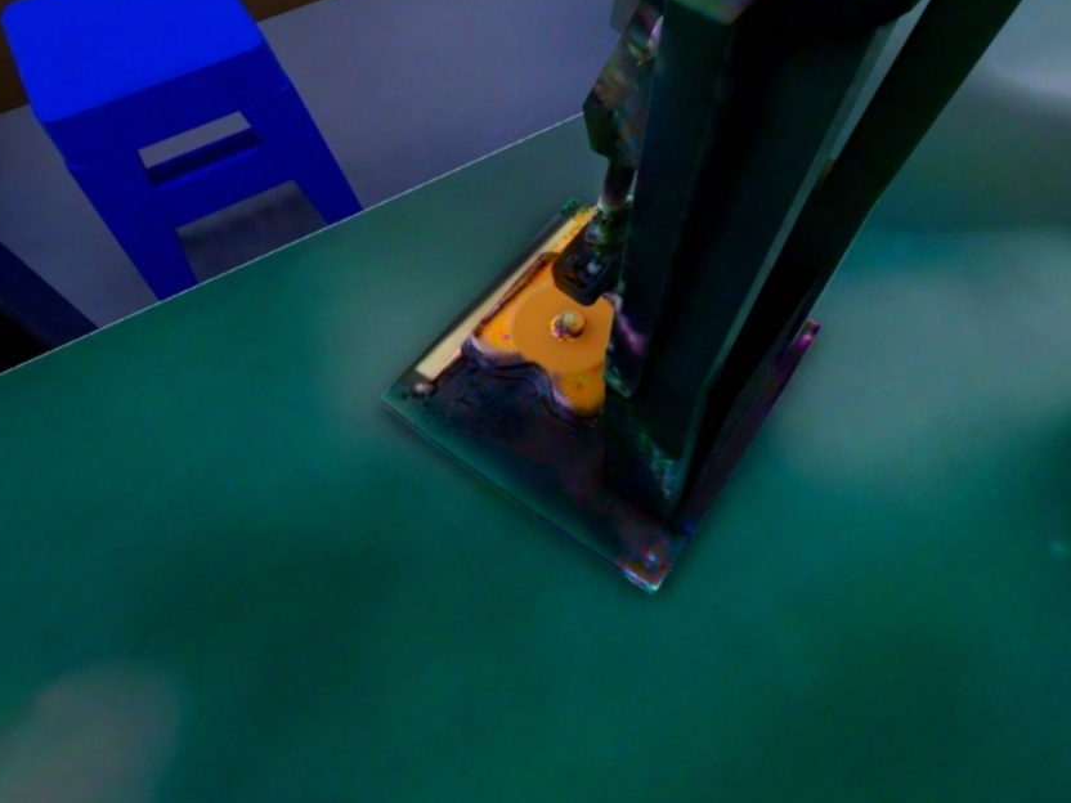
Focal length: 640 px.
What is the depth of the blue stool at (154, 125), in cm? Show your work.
Physical size ≈ 27.2 cm
Opposite edges: (69, 173), (276, 57)
Apparent size = √((276 − 69)² + (173 − 57)²) = 237 px
Depth = focal length × physical size ÷ apparent size = 640 × 27.2 ÷ 237 = 73.5 cm
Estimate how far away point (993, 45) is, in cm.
38.7
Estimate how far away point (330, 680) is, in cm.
22.7
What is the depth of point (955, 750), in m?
0.212
